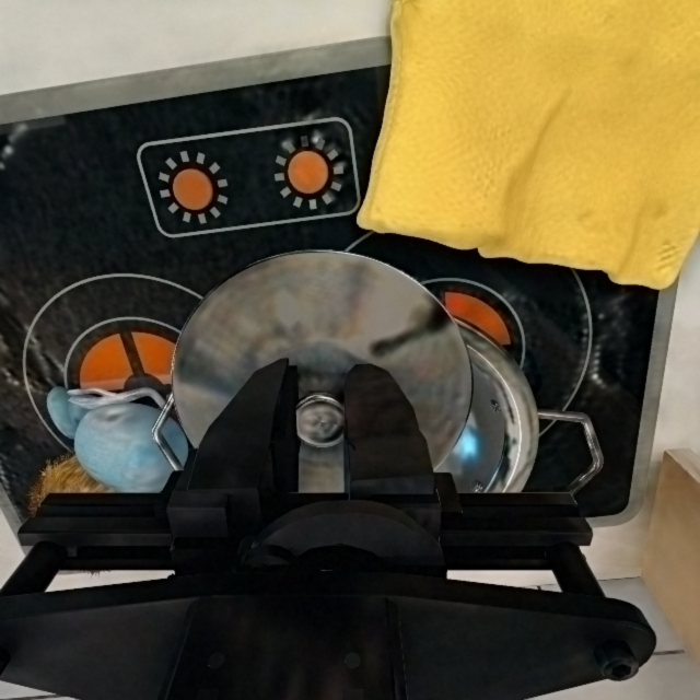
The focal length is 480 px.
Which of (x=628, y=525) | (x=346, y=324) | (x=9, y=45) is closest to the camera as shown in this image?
(x=346, y=324)

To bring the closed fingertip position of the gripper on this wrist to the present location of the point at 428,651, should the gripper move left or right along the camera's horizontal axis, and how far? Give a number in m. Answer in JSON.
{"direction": "right", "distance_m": 0.018}

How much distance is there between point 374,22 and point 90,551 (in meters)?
0.153

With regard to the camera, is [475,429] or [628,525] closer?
[475,429]

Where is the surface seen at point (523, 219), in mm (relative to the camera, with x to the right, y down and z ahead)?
(53, -40, 146)

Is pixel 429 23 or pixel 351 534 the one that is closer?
pixel 351 534

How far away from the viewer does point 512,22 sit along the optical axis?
128 mm

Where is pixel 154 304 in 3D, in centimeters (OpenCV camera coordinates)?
(-7.0, -1.6, 17.0)

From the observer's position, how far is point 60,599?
6.7cm

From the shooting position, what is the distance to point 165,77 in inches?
5.56

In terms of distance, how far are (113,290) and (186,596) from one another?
132 mm

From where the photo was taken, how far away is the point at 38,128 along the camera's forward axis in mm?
147

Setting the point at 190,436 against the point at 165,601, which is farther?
the point at 190,436

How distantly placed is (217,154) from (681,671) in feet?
0.848

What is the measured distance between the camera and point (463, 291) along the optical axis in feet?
0.548

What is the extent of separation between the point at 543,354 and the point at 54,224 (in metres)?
0.177

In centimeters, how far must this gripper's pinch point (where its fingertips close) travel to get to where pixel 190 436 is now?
4.1

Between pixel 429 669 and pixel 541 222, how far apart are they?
12.5 centimetres

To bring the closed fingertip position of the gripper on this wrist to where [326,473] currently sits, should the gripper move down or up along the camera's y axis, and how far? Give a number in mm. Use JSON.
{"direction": "down", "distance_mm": 21}

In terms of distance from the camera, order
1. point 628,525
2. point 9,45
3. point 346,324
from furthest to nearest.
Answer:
point 628,525 > point 9,45 > point 346,324

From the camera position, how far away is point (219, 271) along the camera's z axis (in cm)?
16.5

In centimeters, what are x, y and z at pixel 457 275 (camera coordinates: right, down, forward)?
(3.7, -2.6, 16.5)

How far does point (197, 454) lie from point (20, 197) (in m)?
0.127

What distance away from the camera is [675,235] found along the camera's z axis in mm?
154

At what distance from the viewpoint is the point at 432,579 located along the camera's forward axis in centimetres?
6.7

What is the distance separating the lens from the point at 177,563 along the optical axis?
0.253 ft

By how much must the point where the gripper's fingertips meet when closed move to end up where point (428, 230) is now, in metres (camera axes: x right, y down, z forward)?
(0.029, -0.049, 0.006)
